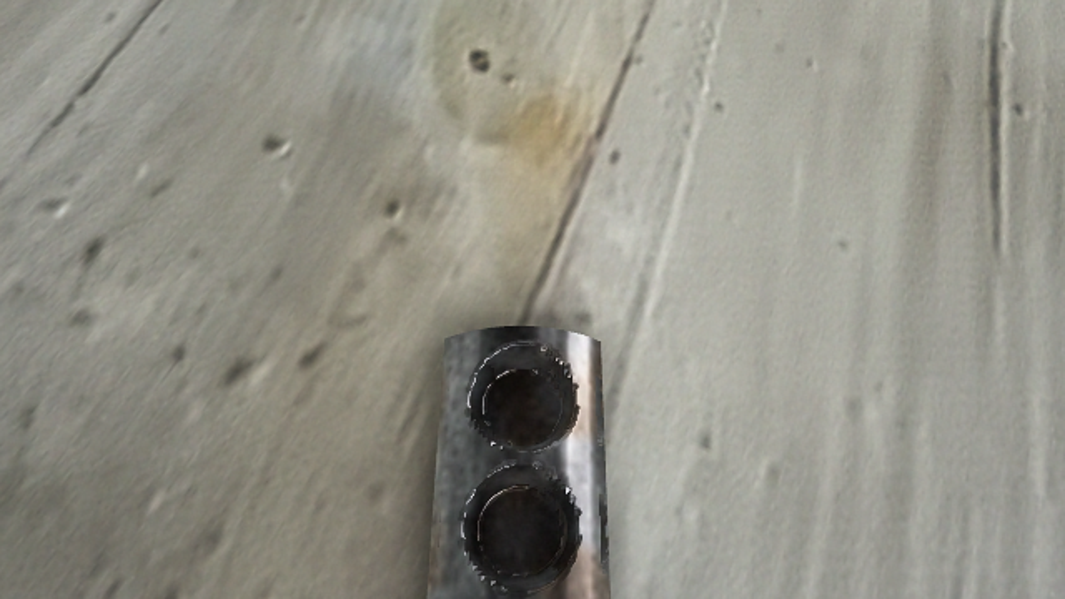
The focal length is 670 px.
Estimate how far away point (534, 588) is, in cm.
11.1
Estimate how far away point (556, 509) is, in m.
0.12
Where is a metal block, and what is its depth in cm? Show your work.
Position in the image: (534, 526)
Edge pixels: (436, 462), (605, 462)
Span in pixels = 605 - 436 = 169 px
Real span ≈ 3.2 cm
Distance = focal length * real span / span in pixels = 670 * 3.2 / 169 = 12.7 cm
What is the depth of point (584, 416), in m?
0.13
